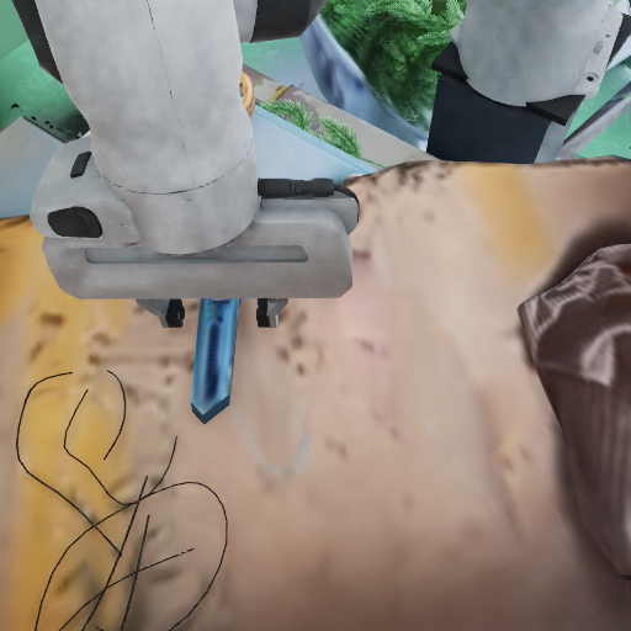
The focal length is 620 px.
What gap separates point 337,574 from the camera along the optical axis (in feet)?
1.30

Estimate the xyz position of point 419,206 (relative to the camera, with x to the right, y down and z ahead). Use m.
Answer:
(0.086, -0.090, 0.508)

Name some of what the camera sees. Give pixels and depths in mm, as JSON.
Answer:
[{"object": "green pine sprig", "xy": [346, 143], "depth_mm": 741}]

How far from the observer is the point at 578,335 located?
0.43m

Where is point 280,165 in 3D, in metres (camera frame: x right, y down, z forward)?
(-0.033, -0.141, 0.581)

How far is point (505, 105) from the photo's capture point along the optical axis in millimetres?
701

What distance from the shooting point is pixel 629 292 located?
436mm

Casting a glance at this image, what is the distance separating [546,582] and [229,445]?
22.5 centimetres

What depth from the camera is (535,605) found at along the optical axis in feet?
1.25

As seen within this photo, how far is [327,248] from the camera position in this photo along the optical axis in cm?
38.4

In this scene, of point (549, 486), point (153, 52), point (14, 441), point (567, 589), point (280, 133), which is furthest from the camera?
point (280, 133)

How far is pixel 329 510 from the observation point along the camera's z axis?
1.361 feet

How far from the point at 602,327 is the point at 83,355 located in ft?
1.25

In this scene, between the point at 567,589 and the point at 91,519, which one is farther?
the point at 91,519

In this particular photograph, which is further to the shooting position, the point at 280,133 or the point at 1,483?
the point at 280,133

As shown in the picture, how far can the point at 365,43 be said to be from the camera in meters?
1.05

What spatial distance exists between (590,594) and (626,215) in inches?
11.77

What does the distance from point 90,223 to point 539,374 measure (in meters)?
0.31
